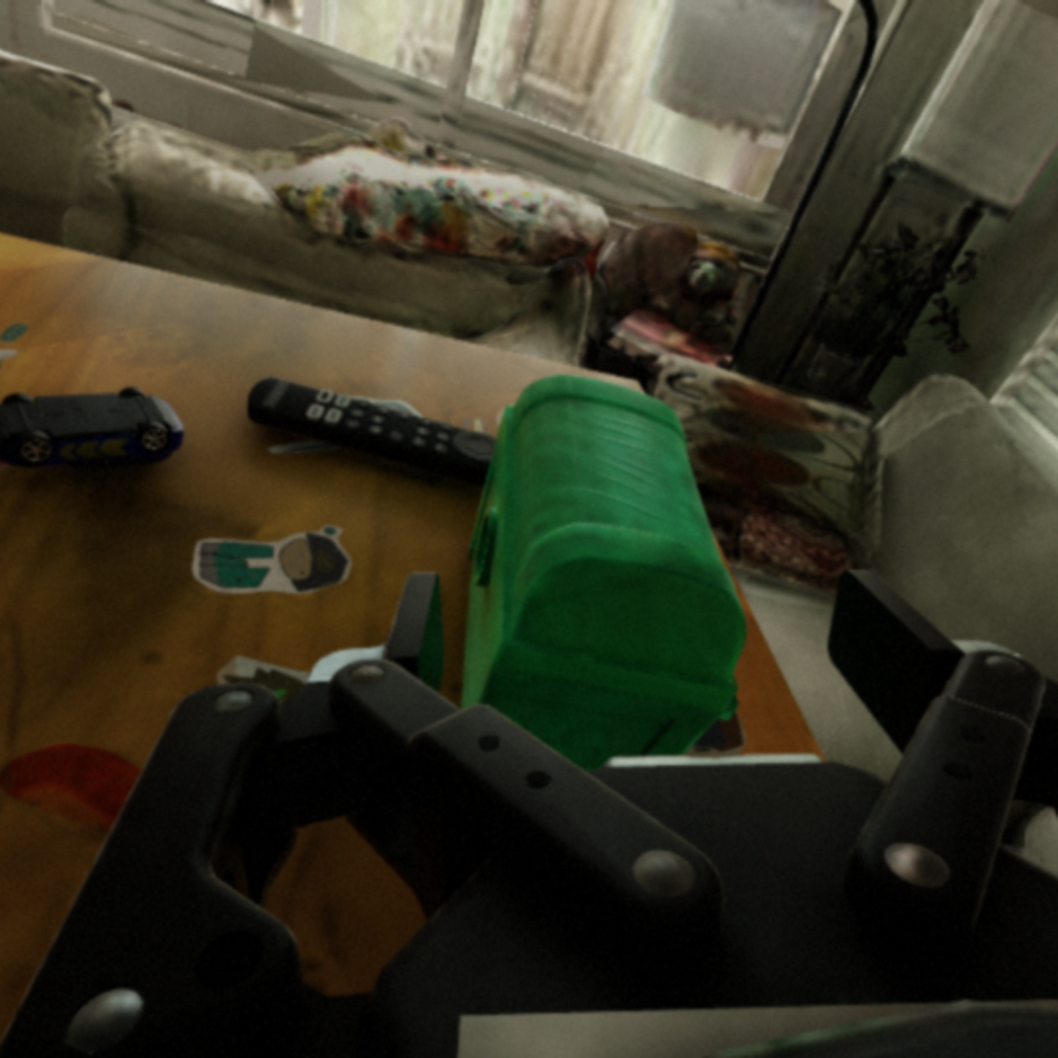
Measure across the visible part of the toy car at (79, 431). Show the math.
Actual size ≈ 3.2 cm
Endpoints: (77, 394), (81, 468)
Size in pixels = √((81 - 77)² + (468 - 394)²) = 74 px
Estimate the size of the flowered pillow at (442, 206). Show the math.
Actual size ≈ 65.7 cm
Endpoints: (248, 166), (602, 239)
Size in pixels = √((602 - 248)² + (239 - 166)²) = 361 px
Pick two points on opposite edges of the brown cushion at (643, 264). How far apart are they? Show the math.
Actual size ≈ 13.8 cm
Endpoints: (624, 236), (658, 286)
Size in pixels = √((658 - 624)² + (286 - 236)²) = 60 px
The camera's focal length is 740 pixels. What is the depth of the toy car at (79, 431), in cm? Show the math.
Depth = focal length · actual size / size in pixels = 740 · 3.2 / 74 = 32.0 cm
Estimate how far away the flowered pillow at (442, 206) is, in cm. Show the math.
Depth = focal length · actual size / size in pixels = 740 · 65.7 / 361 = 134.7 cm
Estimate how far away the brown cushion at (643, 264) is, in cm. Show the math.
Depth = focal length · actual size / size in pixels = 740 · 13.8 / 60 = 170.2 cm
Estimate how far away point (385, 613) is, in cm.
30.0
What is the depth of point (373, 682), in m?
0.110
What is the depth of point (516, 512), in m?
0.253
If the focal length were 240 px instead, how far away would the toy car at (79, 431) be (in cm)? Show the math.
Depth = focal length · actual size / size in pixels = 240 · 3.2 / 74 = 10.4 cm
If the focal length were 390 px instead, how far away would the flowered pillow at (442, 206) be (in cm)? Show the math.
Depth = focal length · actual size / size in pixels = 390 · 65.7 / 361 = 71.0 cm
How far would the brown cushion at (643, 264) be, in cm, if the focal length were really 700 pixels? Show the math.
Depth = focal length · actual size / size in pixels = 700 · 13.8 / 60 = 161.0 cm
